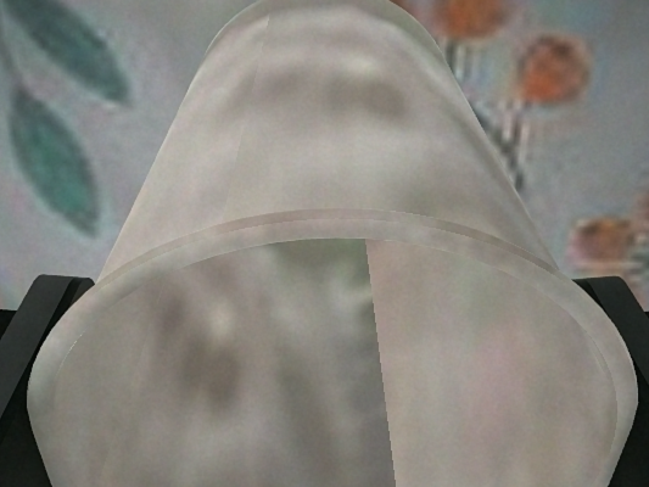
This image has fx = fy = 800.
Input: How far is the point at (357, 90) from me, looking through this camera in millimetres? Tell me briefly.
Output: About 110mm from the camera.
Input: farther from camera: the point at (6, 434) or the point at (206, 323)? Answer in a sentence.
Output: I'd go with the point at (206, 323).
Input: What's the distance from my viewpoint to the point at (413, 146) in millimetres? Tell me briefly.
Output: Approximately 99mm.
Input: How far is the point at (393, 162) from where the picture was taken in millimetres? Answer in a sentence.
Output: Its depth is about 94mm.
